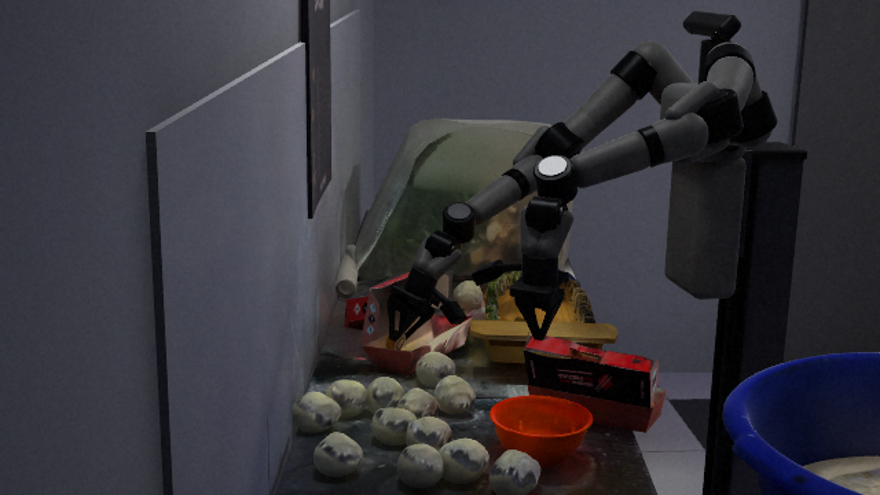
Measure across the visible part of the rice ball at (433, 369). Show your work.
True size ≈ 6.7 cm
Opposite edges: (421, 382), (447, 356)
Size in the image = √((447 − 421)² + (382 − 356)²) = 37 px
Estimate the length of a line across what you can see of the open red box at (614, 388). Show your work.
True size ≈ 25.3 cm
Opposite edges: (526, 370), (663, 399)
Size in the image = √((663 − 526)² + (399 − 370)²) = 140 px
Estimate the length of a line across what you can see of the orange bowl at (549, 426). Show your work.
True size ≈ 15.5 cm
Opposite edges: (495, 404), (580, 445)
Size in the image = √((580 − 495)² + (445 − 404)²) = 94 px
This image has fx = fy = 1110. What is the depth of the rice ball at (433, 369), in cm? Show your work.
Depth = focal length × true size ÷ size in the image = 1110 × 6.7 ÷ 37 = 201.0 cm
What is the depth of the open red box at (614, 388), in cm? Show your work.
Depth = focal length × true size ÷ size in the image = 1110 × 25.3 ÷ 140 = 200.6 cm
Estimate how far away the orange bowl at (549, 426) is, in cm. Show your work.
Depth = focal length × true size ÷ size in the image = 1110 × 15.5 ÷ 94 = 183.0 cm
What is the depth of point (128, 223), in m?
0.883
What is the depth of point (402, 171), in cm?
264.3
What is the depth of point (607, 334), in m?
2.053
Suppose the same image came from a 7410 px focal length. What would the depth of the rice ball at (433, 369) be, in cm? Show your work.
Depth = focal length × true size ÷ size in the image = 7410 × 6.7 ÷ 37 = 1341.8 cm
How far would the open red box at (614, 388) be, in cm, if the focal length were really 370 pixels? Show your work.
Depth = focal length × true size ÷ size in the image = 370 × 25.3 ÷ 140 = 66.9 cm
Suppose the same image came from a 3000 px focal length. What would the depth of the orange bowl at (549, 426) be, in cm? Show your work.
Depth = focal length × true size ÷ size in the image = 3000 × 15.5 ÷ 94 = 494.7 cm
